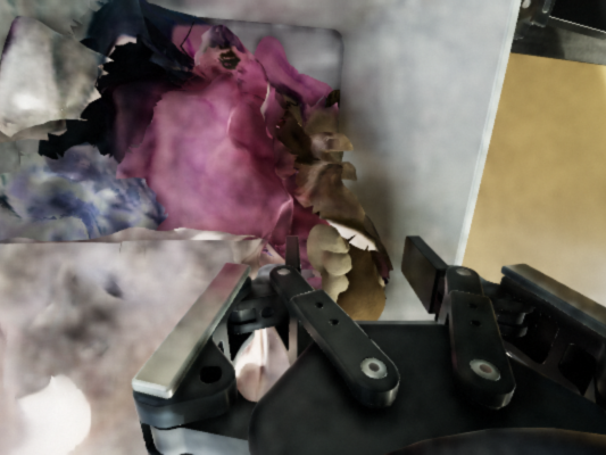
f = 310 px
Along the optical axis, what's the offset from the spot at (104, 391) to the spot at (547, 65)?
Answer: 22.8 centimeters
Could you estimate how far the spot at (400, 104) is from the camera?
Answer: 20.5 centimeters
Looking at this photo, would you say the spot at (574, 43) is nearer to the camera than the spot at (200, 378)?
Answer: no
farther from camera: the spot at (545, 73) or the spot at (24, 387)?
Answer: the spot at (545, 73)
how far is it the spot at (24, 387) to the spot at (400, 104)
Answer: 23.2 centimeters
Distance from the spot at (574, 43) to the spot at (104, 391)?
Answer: 177.3 centimeters
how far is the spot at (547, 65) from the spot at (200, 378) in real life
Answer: 44.3 centimeters
